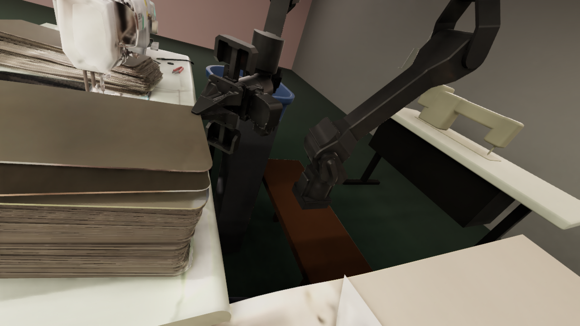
- Give the depth of the grey brown rectangular sheets at 63,133 relative to the camera.
1. 21.6 cm 2. 92.3 cm 3. 44.6 cm 4. 10.4 cm
- 1
- Is distance camera to the spot at pixel 393,157 smaller than 280 cm?
1. No 2. Yes
- 2
- How far does the camera sit from the spot at pixel 385,203?
1. 323.7 cm 2. 200.7 cm 3. 124.4 cm
- 2
